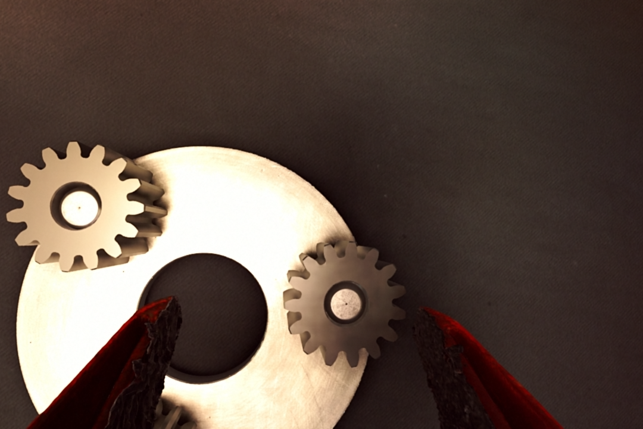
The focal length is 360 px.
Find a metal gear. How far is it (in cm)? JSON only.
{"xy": [128, 217], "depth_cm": 12.0}
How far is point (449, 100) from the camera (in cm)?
16.8
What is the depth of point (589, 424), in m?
0.166
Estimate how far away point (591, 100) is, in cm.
17.5
